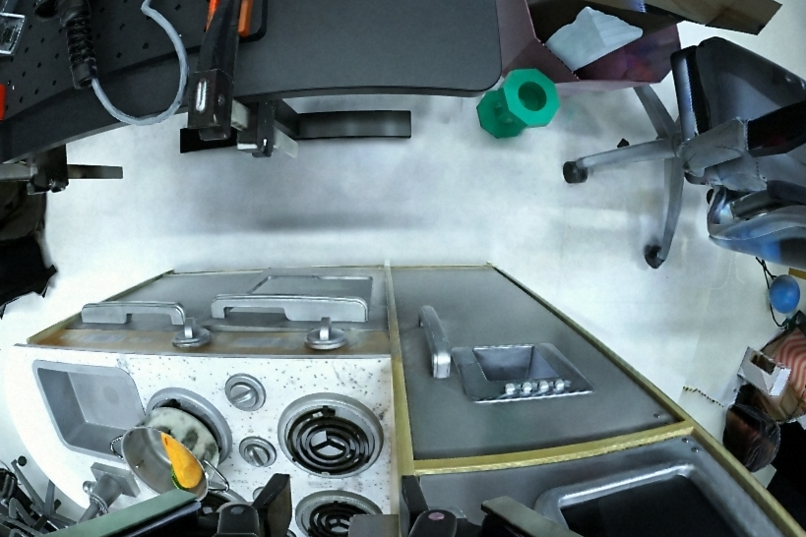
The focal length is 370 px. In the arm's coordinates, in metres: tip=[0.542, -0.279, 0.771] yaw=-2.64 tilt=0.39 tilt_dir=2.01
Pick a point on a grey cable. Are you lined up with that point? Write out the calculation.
Grey cable: at (112, 109)
Going straight down, the gripper lands at: (374, 237)
Offset right in the image ≈ -0.165 m
Offset up in the image ≈ 0.186 m
Image right, in the arm's axes = (cos(yaw), sin(yaw)) = (cos(-2.64), sin(-2.64)) = (-0.877, -0.481)
Image up, in the arm's axes = (-sin(yaw), cos(yaw)) = (0.481, -0.877)
Move = offset right × image right + offset up × image up = -0.165 × (-0.877, -0.481) + 0.186 × (0.481, -0.877) = (0.234, -0.084) m
Goal = tip + move = (0.542, -0.279) + (0.234, -0.084) = (0.776, -0.363) m
Distance to move = √(0.234² + (-0.084)²) = 0.249 m
Lined up (within 0.02 m)? 0.249 ≥ 0.02, so no
